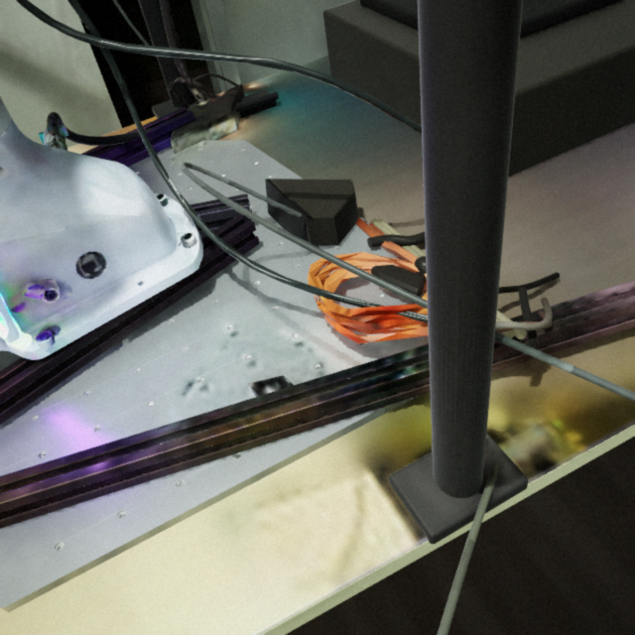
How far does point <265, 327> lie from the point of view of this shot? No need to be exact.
Roughly 48 cm.
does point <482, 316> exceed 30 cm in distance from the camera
no
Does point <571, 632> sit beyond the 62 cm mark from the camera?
yes
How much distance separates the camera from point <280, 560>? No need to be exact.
Depth: 35 cm.
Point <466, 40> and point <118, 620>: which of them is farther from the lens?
It would be point <118, 620>.
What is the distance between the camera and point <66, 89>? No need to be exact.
Estimated at 168 cm.
